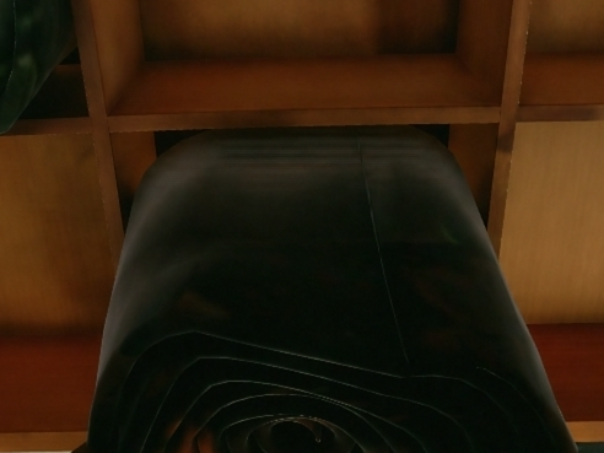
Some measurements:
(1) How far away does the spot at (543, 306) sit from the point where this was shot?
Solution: ~0.223 metres.
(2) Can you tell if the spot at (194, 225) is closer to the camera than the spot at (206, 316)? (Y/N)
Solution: N.
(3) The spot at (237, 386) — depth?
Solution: ~0.120 metres.
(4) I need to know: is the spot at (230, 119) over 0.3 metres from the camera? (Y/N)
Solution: N.
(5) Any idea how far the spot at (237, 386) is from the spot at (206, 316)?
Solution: ~0.026 metres.
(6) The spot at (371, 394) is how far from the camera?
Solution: ~0.113 metres.
